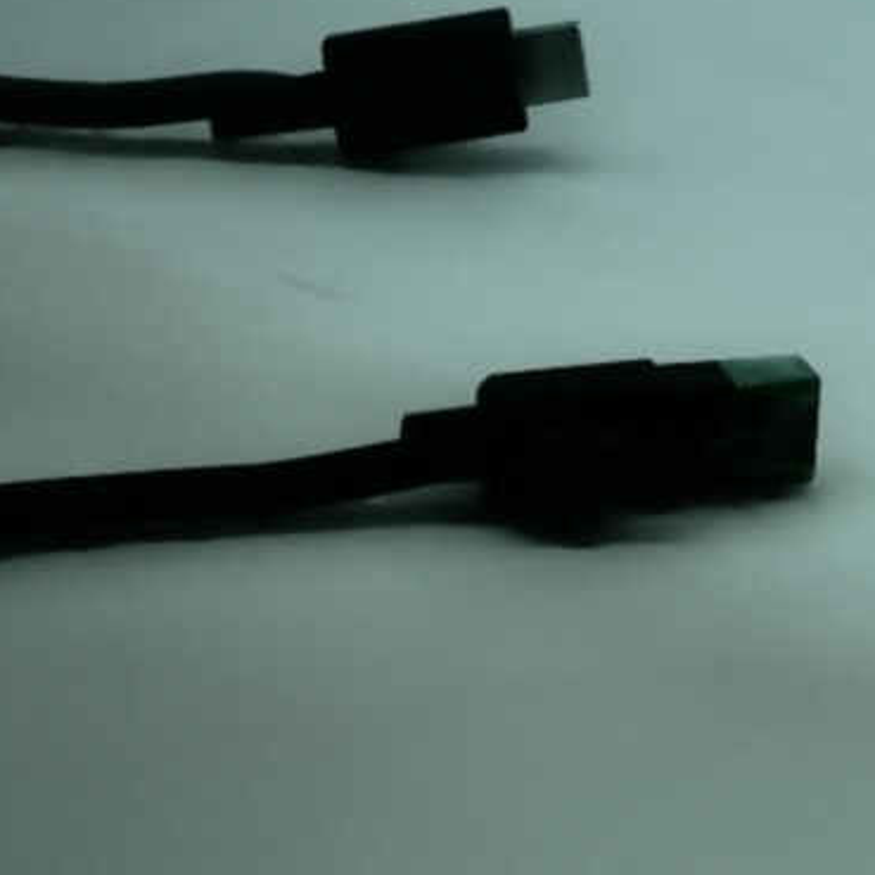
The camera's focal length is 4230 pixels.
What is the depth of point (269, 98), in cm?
49.3
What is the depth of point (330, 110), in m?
0.493
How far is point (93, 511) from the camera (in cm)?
40.5
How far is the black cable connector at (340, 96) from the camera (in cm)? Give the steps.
Real span ≈ 4.4 cm
Endpoints: (209, 117), (585, 58)
Span in pixels = √((585 - 209)² + (117 - 58)²) = 381 px
Depth = focal length × real span / span in pixels = 4230 × 4.4 / 381 = 48.9 cm
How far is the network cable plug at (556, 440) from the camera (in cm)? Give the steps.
Real span ≈ 4.1 cm
Endpoints: (412, 455), (817, 414)
Span in pixels = √((817 - 412)² + (455 - 414)²) = 407 px
Depth = focal length × real span / span in pixels = 4230 × 4.1 / 407 = 42.6 cm
